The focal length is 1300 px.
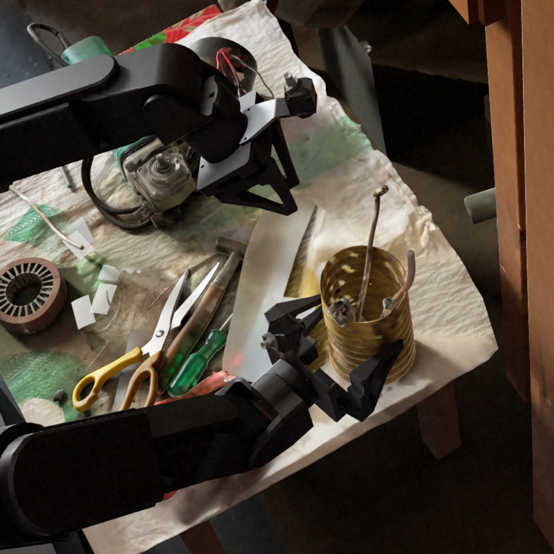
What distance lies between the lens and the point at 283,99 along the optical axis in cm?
120.5

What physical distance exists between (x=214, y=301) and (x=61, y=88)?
371 millimetres

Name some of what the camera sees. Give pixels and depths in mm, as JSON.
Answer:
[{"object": "metal rod", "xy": [381, 190], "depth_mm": 1294}, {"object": "yellow handled scissors", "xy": [152, 363], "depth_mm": 1418}, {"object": "motor stator core", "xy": [15, 270], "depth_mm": 1529}, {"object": "green screwdriver", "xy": [191, 377], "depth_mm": 1411}, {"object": "wooden handled hammer", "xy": [170, 356], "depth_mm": 1427}]

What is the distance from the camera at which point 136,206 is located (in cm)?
156.2

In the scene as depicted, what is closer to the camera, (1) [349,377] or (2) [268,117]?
(2) [268,117]

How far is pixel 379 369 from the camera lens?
1.294 m

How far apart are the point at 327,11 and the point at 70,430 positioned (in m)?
0.830

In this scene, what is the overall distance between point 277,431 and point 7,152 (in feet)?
1.219

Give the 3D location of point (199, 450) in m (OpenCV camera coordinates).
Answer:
(-0.072, 0.160, 1.197)

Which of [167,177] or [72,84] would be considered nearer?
[72,84]

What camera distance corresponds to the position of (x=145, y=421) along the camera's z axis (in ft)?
3.631

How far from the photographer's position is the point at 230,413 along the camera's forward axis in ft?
4.055

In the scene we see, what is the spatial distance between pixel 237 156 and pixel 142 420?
26.7cm

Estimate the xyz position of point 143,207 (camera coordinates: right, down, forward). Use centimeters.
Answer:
(-16.0, -8.3, 155.0)

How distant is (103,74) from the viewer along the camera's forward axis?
3.833 feet

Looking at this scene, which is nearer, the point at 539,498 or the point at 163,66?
the point at 163,66

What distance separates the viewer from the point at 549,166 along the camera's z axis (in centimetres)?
85.4

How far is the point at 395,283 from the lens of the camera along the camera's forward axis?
53.01 inches
